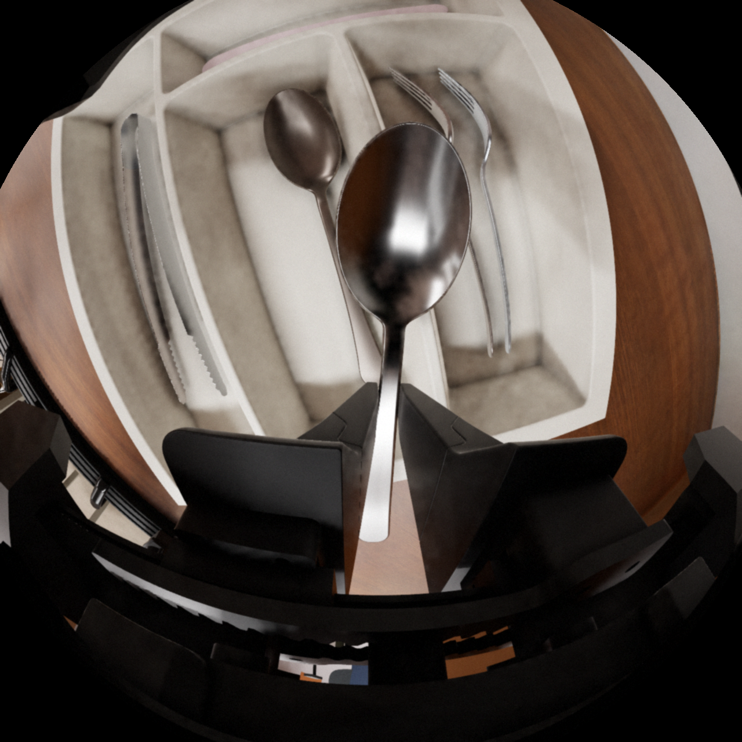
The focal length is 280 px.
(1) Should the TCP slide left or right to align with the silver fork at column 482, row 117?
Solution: From what I can see, right.
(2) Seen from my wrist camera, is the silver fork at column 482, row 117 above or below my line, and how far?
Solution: Move 14.0 cm up.
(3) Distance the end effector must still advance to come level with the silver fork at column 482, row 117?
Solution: Around 5.8 cm forward.
